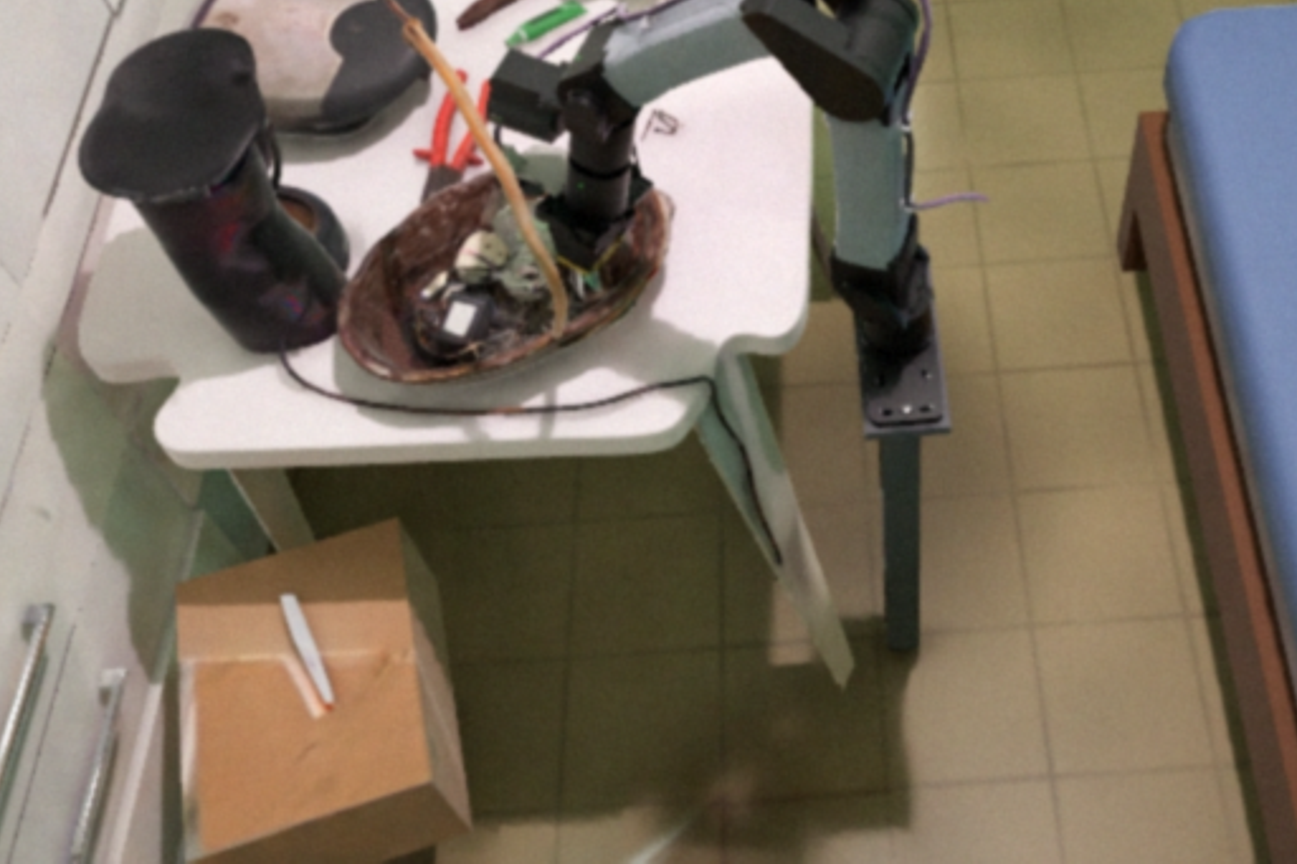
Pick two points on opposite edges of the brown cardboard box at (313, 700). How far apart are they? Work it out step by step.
True size ≈ 27.5 cm
Edges: (179, 720), (450, 681)
Apparent size = √((450 - 179)² + (720 - 681)²) = 274 px
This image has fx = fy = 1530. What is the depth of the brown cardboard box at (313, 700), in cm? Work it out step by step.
Distance from the camera = focal length · true size / apparent size = 1530 · 27.5 / 274 = 153.6 cm
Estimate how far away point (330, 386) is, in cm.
147.9
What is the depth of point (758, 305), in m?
1.51
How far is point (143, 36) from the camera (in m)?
1.76
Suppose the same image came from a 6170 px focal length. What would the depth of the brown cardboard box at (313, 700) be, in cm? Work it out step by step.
Distance from the camera = focal length · true size / apparent size = 6170 · 27.5 / 274 = 619.3 cm
